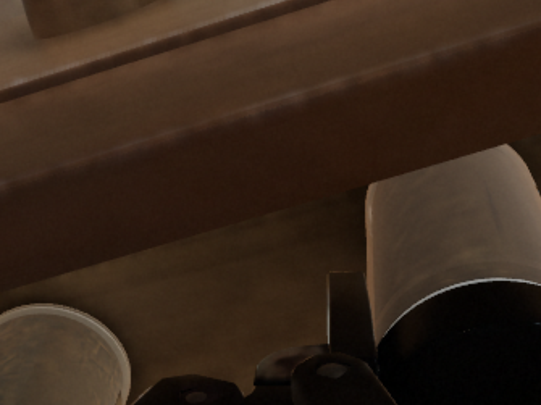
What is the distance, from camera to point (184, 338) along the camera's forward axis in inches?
9.31

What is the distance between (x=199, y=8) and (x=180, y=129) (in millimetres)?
40

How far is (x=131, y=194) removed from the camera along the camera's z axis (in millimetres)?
88

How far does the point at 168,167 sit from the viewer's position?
0.285ft

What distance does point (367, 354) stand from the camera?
13.1 cm

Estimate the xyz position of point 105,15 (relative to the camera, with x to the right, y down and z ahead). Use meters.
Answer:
(-0.027, -0.030, 0.141)

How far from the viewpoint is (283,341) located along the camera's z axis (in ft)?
0.774

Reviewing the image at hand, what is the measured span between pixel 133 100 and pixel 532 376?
2.93 inches

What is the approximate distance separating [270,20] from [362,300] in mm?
61

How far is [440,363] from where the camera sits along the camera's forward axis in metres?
0.129

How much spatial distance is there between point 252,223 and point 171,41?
11.9 centimetres

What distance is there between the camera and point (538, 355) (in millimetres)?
127

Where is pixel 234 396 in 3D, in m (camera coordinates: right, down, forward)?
(-0.005, 0.026, 0.116)

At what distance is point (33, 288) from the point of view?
0.761ft

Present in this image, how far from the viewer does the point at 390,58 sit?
0.276 feet

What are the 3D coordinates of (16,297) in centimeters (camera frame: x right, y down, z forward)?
(-6.7, 2.5, 23.3)
